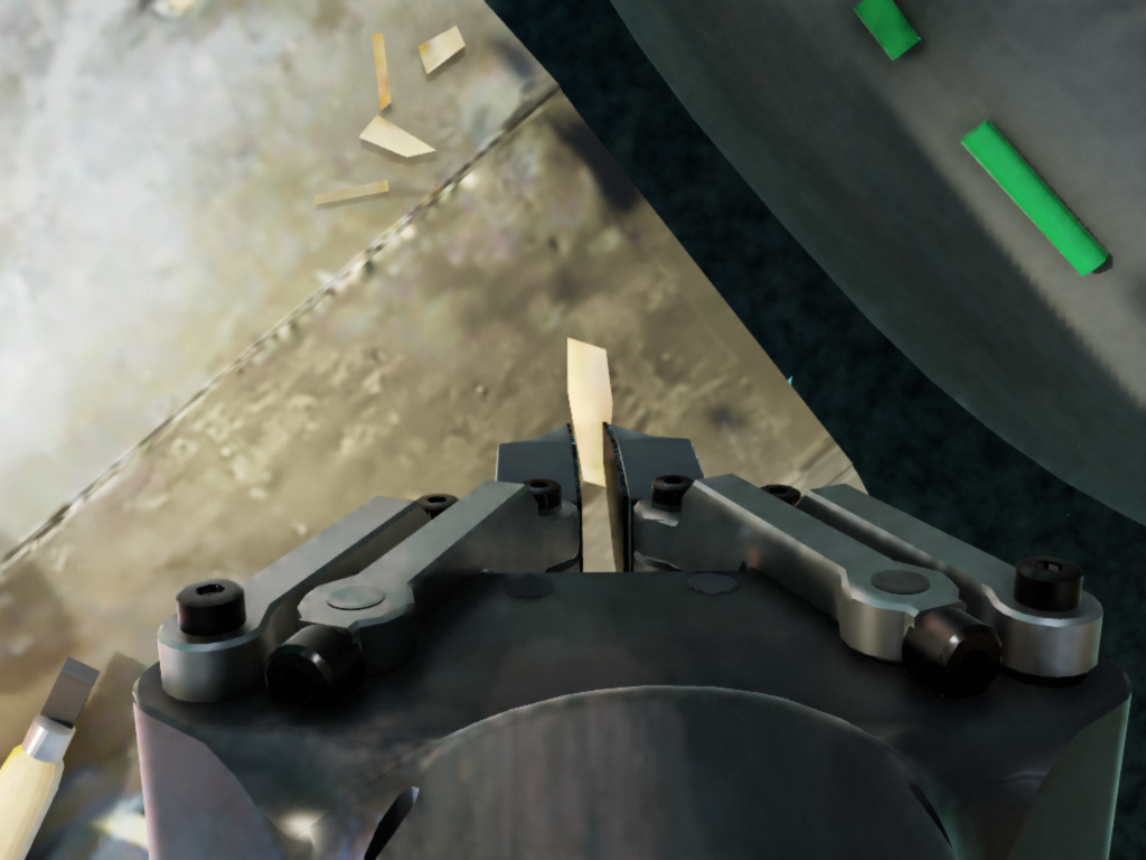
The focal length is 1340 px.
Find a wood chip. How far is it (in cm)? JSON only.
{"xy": [592, 382], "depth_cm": 23.2}
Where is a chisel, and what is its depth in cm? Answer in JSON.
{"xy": [19, 797], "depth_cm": 27.1}
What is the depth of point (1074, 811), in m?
0.120
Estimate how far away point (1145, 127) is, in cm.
28.8
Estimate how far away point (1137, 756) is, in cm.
56.3
